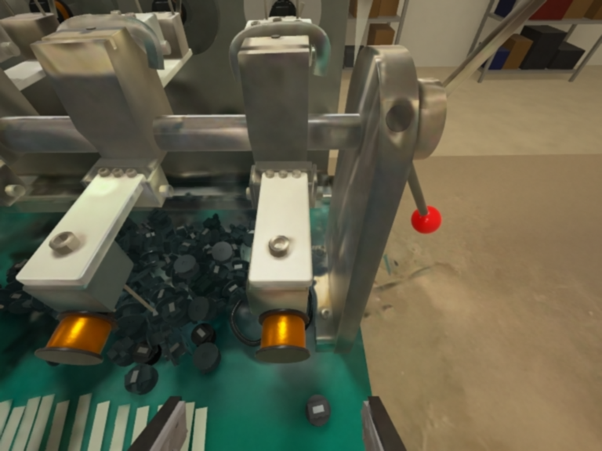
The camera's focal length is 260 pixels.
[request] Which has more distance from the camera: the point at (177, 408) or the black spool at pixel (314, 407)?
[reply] The black spool at pixel (314, 407).
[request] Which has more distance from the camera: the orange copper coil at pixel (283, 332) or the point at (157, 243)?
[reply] The point at (157, 243).
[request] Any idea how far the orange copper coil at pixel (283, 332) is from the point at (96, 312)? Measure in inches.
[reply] 3.9 in.
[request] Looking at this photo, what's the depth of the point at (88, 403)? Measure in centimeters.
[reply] 30.7 cm.
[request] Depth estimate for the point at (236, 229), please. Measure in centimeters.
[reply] 45.6 cm.
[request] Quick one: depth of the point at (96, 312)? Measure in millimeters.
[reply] 135 mm.
